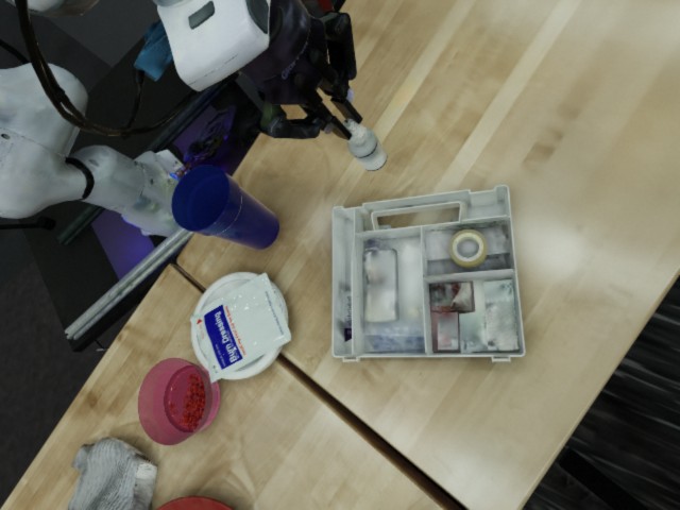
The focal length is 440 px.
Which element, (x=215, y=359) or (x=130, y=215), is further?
(x=130, y=215)

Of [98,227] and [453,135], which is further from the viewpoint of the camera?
[98,227]

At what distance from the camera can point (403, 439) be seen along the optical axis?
21.21 inches

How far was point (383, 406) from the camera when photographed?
0.556m

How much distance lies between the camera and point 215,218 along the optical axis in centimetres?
62.7

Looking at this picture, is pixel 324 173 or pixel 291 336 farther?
pixel 324 173

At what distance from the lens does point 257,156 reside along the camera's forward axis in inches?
28.05

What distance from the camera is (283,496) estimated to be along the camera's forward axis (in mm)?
575

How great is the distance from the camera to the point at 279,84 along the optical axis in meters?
0.376

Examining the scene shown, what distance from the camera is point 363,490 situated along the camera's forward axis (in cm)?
54.2

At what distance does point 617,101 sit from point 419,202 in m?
0.271

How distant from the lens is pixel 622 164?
522 mm

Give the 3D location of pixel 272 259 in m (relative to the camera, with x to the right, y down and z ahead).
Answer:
(-0.102, 0.007, 0.660)

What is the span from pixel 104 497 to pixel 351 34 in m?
0.695

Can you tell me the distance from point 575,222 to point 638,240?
0.220 ft

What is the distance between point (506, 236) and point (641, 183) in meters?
0.163

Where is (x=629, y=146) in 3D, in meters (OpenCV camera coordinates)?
(0.348, -0.131, 0.523)

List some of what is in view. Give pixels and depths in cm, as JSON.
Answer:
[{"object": "pink bowl", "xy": [152, 408], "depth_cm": 64.2}, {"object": "small red chunks", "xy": [187, 418], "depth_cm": 63.9}, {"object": "white compartment tray", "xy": [400, 269], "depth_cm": 58.5}, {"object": "blue cup", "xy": [217, 216], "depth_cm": 63.1}, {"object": "white packet", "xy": [227, 345], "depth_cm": 61.4}]
